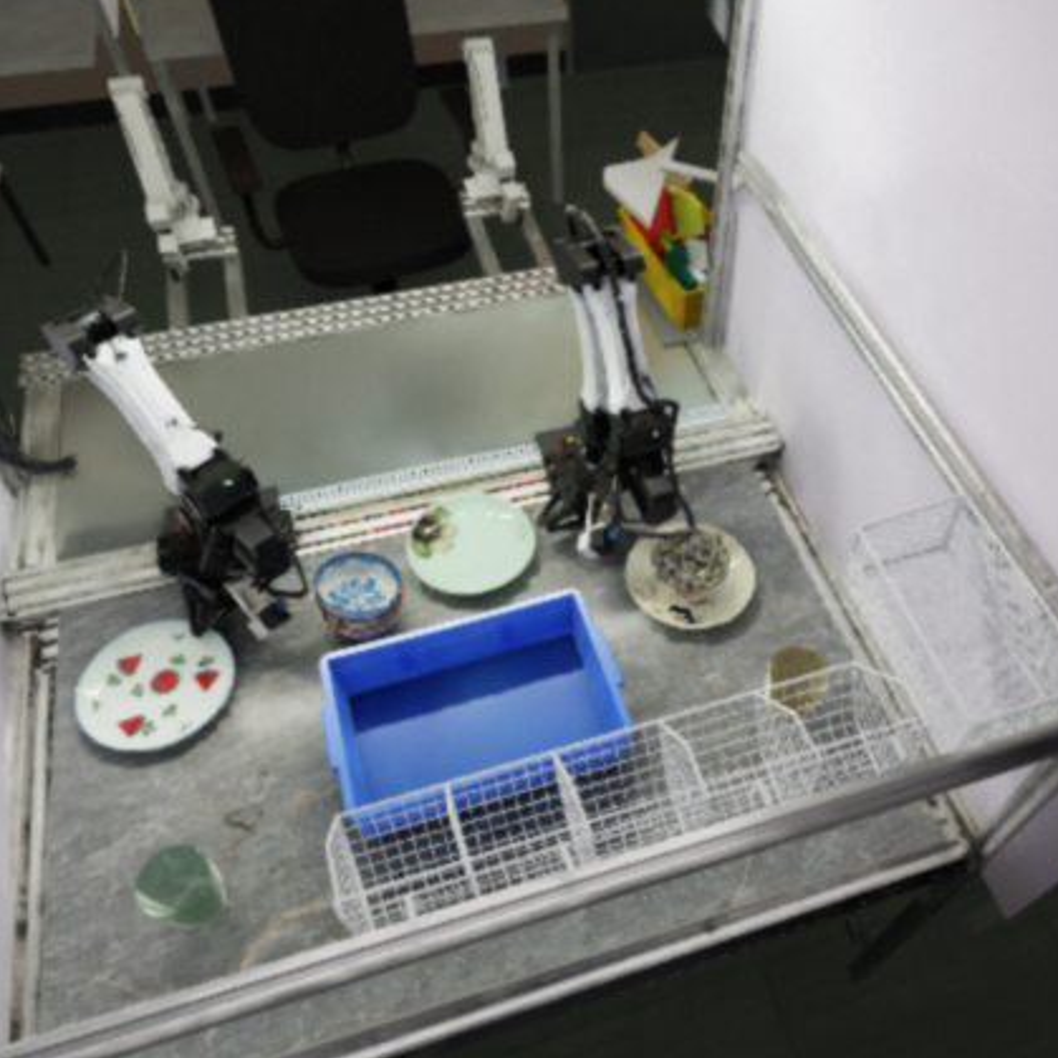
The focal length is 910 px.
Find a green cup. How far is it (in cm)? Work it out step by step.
Position in the image: (165, 874)
Edge pixels: (150, 858), (213, 921)
Apparent size = sqrt((213 - 150)^2 + (921 - 858)^2) = 89 px
Actual size: about 10.6 cm
Depth = focal length * actual size / apparent size = 910 * 10.6 / 89 = 108.4 cm
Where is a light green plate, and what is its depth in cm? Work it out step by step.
Position in the image: (486, 536)
Edge pixels: (406, 544), (535, 544)
Apparent size = 535 - 406 = 129 px
Actual size: about 19.9 cm
Depth = focal length * actual size / apparent size = 910 * 19.9 / 129 = 140.4 cm
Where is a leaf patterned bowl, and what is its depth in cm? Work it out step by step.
Position in the image: (695, 554)
Edge pixels: (656, 573), (729, 557)
Apparent size = sqrt((729 - 656)^2 + (573 - 557)^2) = 75 px
Actual size: about 11.4 cm
Depth = focal length * actual size / apparent size = 910 * 11.4 / 75 = 138.3 cm
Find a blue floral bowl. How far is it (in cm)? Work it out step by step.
Position in the image: (374, 582)
Edge pixels: (313, 585), (400, 585)
Apparent size = 400 - 313 = 87 px
Actual size: about 11.7 cm
Depth = focal length * actual size / apparent size = 910 * 11.7 / 87 = 122.4 cm
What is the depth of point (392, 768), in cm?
121.7
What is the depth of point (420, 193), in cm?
249.5
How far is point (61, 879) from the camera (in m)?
1.119
